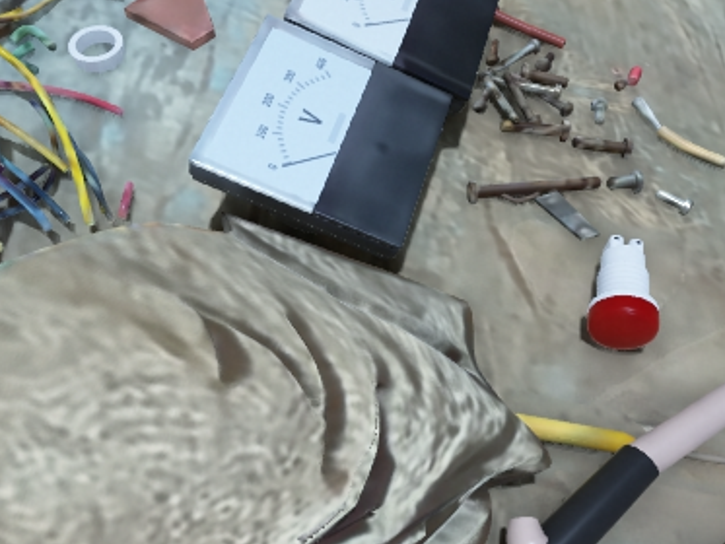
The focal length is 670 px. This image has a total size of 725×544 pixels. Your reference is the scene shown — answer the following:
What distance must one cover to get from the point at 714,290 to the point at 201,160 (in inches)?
8.91

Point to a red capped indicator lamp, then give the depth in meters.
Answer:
(630, 321), 0.264 meters

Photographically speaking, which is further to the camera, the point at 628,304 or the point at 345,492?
the point at 628,304

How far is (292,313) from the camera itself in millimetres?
225

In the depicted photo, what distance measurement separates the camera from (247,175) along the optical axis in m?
0.263

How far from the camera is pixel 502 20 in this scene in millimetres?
389

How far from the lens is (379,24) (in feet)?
1.029

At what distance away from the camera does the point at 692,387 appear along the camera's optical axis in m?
0.274

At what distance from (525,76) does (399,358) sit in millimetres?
207

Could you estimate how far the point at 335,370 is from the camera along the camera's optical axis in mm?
203

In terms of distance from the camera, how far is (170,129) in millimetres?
345

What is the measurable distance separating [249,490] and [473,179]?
7.86 inches

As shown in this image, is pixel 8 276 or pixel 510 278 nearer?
pixel 8 276

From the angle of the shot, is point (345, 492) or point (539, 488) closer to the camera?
point (345, 492)

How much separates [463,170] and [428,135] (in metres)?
0.046

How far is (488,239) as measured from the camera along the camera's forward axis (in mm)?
312

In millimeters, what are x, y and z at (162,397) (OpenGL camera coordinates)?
(-59, -37, -194)

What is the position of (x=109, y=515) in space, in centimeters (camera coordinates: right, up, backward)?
(-7.0, -6.8, -18.1)

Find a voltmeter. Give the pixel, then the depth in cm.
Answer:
[346,177], 27.4 cm
